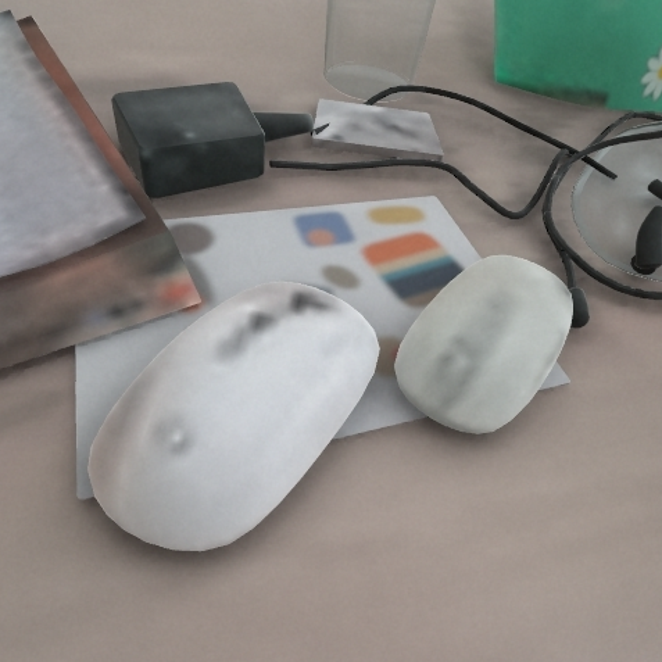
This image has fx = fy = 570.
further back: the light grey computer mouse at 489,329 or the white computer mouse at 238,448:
light grey computer mouse
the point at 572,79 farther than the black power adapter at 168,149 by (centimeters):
15.9
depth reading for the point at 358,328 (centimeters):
22.2
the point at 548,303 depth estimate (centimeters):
23.9
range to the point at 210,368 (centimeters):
19.4
